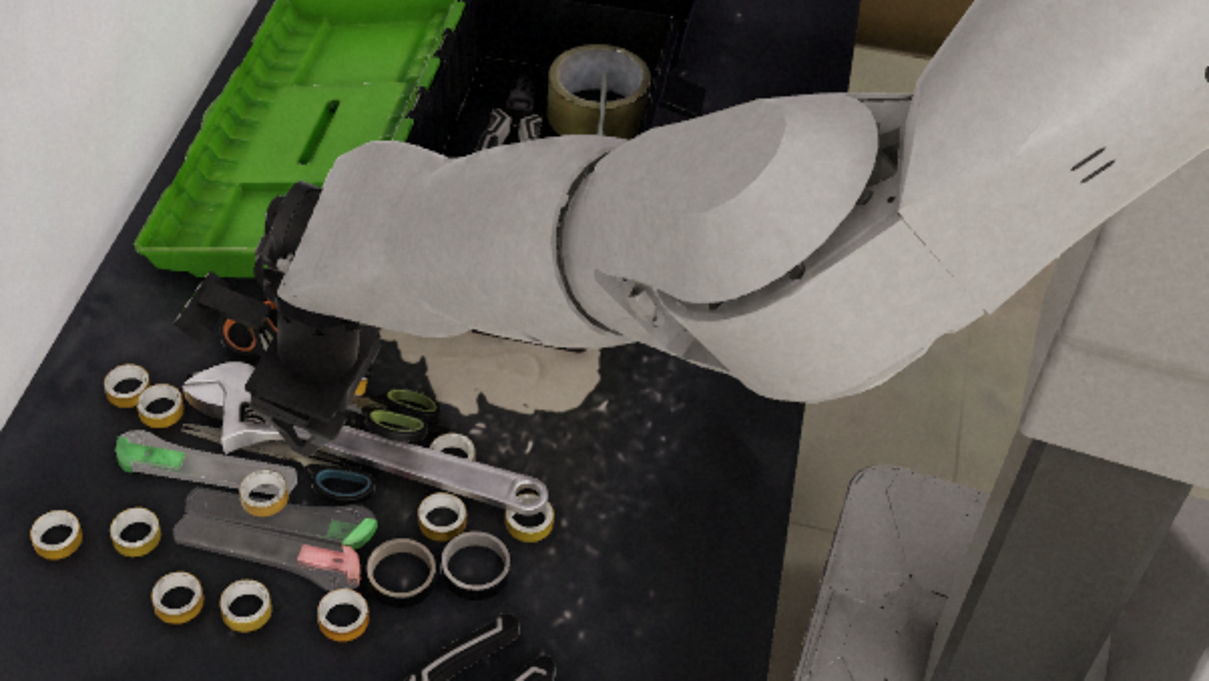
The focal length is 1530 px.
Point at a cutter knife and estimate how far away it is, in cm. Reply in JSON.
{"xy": [211, 537], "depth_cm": 111.8}
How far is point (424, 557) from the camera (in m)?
1.105
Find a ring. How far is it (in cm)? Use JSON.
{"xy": [398, 547], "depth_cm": 111.0}
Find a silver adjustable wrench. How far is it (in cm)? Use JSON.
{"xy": [491, 481], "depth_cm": 113.3}
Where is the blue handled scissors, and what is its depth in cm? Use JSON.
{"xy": [320, 471], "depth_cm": 115.7}
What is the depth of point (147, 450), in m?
1.171
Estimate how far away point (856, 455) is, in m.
2.081
